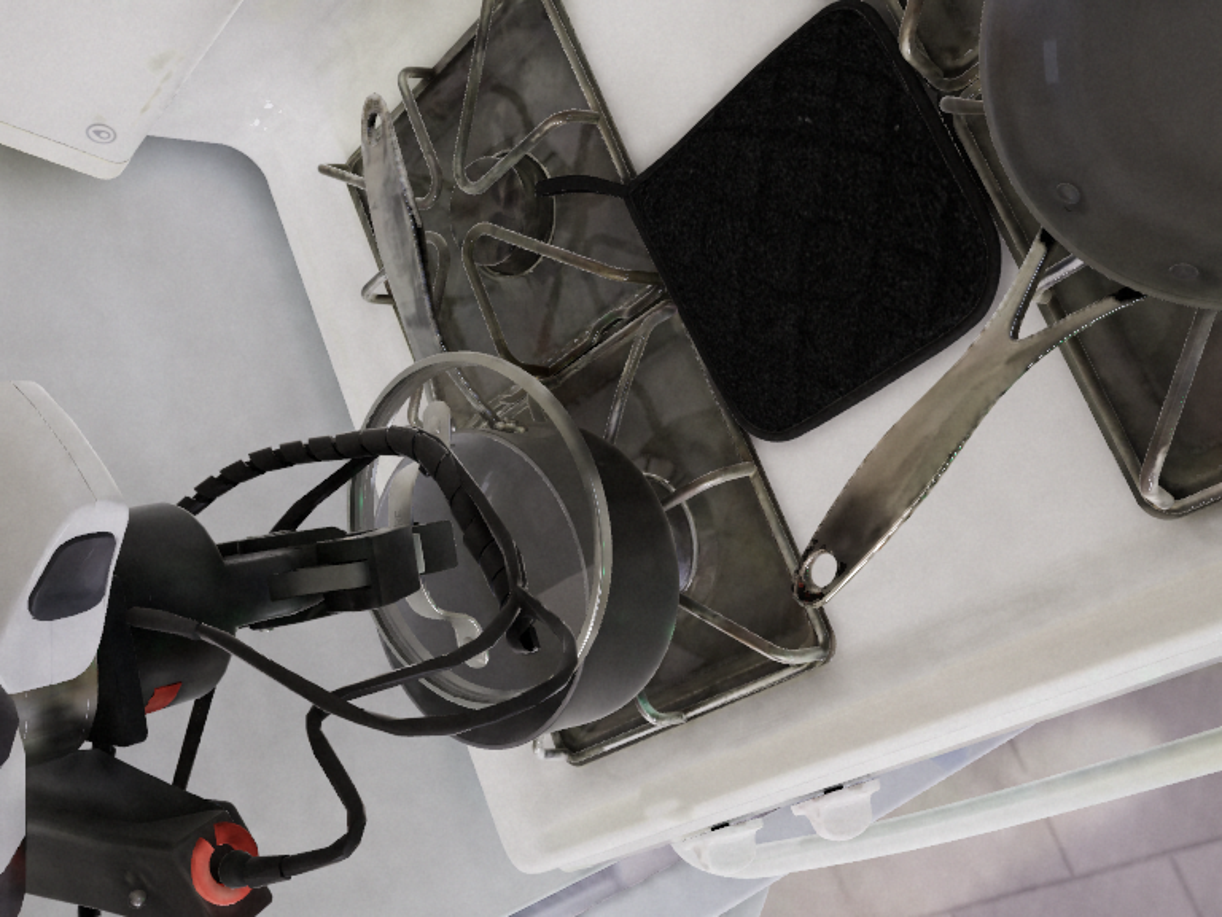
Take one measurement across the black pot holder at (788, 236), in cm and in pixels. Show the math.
Real size ≈ 17.6 cm
Edges: (711, 109), (881, 389)
Size in the image = √((881 - 711)² + (389 - 109)²) = 328 px
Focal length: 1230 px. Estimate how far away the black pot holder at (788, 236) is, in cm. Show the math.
Depth = focal length · real size / size in the image = 1230 · 17.6 / 328 = 66.0 cm
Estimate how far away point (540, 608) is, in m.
0.410
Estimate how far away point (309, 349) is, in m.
0.915
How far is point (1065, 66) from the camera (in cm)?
49.0
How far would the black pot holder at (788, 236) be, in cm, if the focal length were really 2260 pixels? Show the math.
Depth = focal length · real size / size in the image = 2260 · 17.6 / 328 = 121.3 cm
